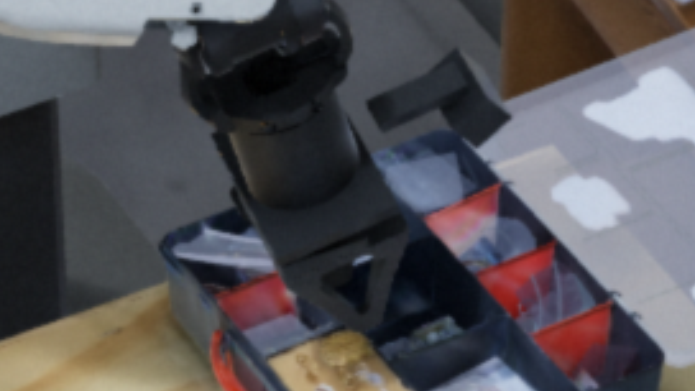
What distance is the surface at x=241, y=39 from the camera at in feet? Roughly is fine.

8

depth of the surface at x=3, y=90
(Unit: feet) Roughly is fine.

10

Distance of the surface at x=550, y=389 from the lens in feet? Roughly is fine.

8

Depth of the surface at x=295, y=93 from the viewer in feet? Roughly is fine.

8

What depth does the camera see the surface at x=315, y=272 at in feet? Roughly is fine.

8

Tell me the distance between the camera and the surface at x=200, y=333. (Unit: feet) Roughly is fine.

9

